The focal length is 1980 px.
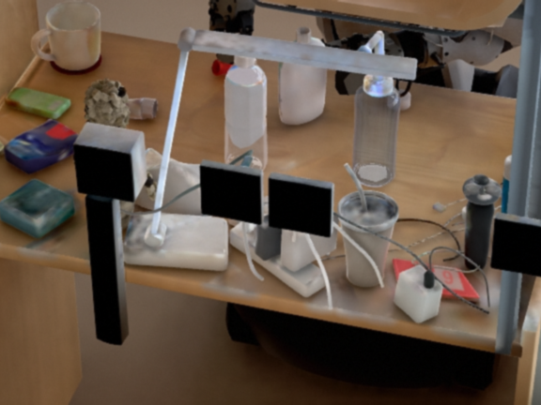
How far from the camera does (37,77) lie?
3174mm

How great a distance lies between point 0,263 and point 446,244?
2.517ft

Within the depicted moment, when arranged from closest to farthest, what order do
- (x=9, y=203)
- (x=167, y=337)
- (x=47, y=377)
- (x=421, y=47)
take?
1. (x=9, y=203)
2. (x=421, y=47)
3. (x=47, y=377)
4. (x=167, y=337)

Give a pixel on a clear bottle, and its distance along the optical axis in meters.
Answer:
(372,158), 2.912 meters

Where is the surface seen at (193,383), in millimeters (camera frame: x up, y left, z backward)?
(-339, 145, -3702)

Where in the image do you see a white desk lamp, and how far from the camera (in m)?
(368, 60), 2.556 m

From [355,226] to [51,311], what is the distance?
959mm

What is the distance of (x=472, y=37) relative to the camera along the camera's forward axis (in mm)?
3064

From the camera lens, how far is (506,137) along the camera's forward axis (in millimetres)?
3046

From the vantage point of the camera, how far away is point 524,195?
2.51 metres

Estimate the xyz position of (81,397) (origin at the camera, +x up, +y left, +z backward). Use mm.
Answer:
(-361, 351, -3673)

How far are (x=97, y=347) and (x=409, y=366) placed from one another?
0.62 meters

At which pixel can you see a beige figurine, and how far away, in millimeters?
(113,99), 2729 millimeters

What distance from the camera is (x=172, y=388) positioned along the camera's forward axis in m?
3.69

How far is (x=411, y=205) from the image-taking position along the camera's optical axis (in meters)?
2.91

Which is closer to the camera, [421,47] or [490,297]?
[490,297]

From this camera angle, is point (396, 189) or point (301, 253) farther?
point (396, 189)

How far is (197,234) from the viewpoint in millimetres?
2811

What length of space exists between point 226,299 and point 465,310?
332mm

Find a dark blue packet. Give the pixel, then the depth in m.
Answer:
(34, 146), 2.988 m

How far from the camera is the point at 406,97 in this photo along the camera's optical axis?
3097 millimetres

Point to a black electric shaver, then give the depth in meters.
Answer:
(477, 245), 2.758 meters
